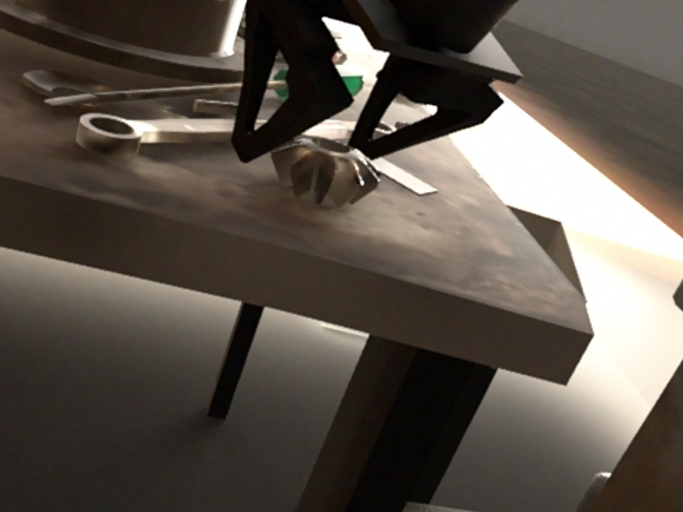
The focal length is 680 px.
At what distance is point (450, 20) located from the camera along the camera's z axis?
0.862ft

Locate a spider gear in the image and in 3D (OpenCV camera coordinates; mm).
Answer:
(320, 176), at (-10, -39, 325)

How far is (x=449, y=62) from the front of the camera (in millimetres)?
275

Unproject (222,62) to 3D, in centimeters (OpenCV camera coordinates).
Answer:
(-7.9, -12.9, 44.6)

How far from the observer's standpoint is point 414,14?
26.4 cm

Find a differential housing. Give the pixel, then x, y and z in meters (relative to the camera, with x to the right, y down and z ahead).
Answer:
(190, 31), at (-0.096, -0.144, 0.426)

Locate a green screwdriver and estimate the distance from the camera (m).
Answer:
[146,96], 0.366 m

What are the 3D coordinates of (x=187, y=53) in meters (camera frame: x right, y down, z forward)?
(-0.099, -0.131, 0.432)

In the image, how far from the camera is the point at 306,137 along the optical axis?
344mm

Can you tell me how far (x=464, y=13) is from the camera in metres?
0.26

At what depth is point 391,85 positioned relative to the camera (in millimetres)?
359

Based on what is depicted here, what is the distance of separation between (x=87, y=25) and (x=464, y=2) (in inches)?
9.71

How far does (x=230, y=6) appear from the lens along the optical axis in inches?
17.50

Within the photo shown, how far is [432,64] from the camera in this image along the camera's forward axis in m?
0.27

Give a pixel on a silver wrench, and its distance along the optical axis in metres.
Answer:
(101, 141), 0.300 metres
